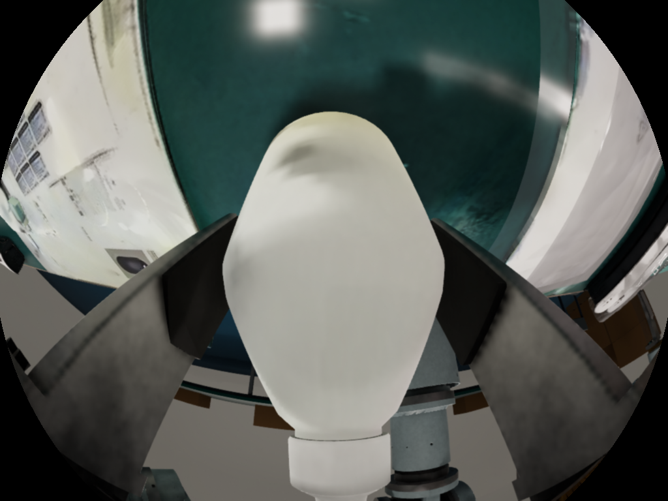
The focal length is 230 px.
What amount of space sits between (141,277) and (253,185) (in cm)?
4.8

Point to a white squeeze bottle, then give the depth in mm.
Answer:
[321,327], 44 mm

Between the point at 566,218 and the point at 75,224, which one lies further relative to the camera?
the point at 75,224

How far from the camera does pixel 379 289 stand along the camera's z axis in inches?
1.82

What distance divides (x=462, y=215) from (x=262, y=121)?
0.17m

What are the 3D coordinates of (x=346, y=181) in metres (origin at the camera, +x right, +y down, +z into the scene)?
(0.003, -0.017, 0.056)

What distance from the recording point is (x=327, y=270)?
1.80 inches

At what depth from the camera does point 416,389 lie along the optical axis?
310 millimetres

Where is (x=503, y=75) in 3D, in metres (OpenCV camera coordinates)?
(0.107, -0.110, 0.091)

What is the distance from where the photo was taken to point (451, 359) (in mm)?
327

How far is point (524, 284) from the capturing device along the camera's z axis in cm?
4.1

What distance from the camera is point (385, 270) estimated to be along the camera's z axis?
4.7cm

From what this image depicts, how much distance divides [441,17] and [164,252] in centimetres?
31.6

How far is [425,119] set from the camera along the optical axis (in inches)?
4.84

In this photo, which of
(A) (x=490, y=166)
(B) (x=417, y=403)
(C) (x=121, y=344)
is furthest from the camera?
(B) (x=417, y=403)

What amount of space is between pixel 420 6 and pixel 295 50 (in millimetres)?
74

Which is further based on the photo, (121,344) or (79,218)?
(79,218)

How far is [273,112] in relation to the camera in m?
0.12
